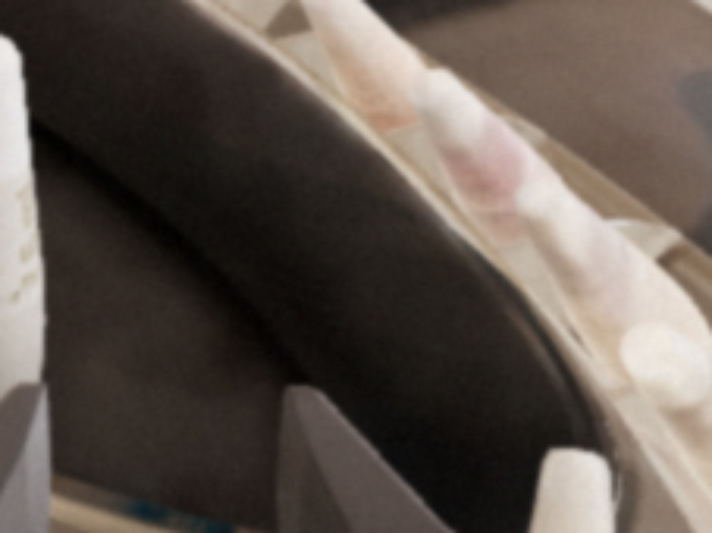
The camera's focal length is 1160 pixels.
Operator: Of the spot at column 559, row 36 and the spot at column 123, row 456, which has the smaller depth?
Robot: the spot at column 123, row 456
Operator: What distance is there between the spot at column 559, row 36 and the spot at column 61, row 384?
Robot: 0.715m
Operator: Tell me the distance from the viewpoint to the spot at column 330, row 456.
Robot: 0.096m
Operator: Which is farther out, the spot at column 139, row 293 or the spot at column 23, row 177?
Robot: the spot at column 139, row 293
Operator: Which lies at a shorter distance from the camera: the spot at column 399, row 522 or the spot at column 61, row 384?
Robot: the spot at column 399, row 522
